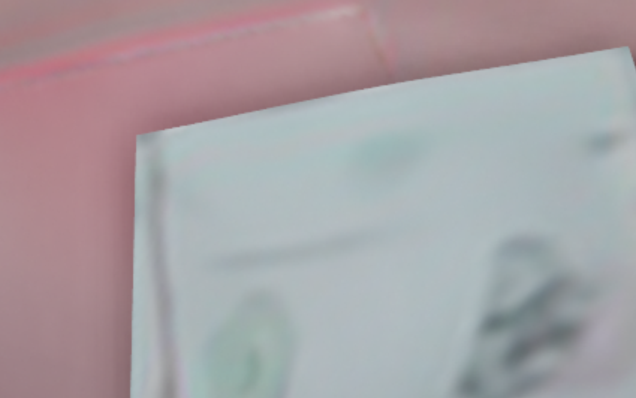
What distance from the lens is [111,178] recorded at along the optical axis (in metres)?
0.16

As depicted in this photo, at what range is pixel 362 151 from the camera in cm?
14.0

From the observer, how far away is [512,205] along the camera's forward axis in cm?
13.4

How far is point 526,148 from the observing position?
0.14m

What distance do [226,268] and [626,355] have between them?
0.175 ft

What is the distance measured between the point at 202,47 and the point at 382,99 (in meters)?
0.03

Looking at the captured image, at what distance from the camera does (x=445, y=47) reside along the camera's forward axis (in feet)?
0.50

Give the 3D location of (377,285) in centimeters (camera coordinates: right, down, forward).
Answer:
(0.8, 1.1, 13.5)

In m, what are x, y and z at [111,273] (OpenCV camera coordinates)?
(-0.030, 0.010, 0.161)

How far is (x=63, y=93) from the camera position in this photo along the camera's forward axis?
0.528 feet

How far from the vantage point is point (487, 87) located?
0.14m

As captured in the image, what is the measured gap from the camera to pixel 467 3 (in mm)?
151

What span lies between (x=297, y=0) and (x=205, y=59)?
1.6 cm

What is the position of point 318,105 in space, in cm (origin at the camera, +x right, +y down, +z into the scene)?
(0.0, -1.2, 14.3)

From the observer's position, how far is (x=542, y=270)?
0.13 metres
